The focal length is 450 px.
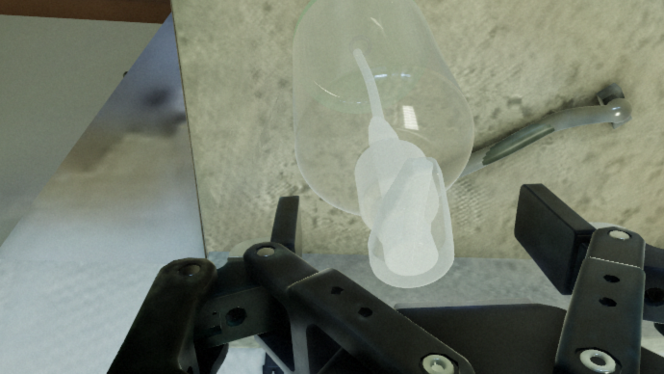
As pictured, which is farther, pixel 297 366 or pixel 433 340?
pixel 297 366

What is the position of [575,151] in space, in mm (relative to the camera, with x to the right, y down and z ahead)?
(173, -25, 326)

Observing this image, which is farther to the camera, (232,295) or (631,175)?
(631,175)

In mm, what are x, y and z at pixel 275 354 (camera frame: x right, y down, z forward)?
(-14, 43, 115)

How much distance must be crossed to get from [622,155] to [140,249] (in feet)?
1.269

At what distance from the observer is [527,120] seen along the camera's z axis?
309 mm

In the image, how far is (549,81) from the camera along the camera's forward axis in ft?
0.958

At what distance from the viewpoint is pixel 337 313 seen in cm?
8.6

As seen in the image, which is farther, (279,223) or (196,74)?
(196,74)

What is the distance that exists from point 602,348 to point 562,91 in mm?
259

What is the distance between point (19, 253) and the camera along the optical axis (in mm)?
372

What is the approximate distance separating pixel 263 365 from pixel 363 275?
105 mm

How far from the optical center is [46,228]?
0.397 m

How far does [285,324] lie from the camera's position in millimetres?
122

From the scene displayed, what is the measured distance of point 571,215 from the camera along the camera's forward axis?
0.447 ft

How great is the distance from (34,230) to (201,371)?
14.46 inches

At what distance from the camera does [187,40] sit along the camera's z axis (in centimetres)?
26.5
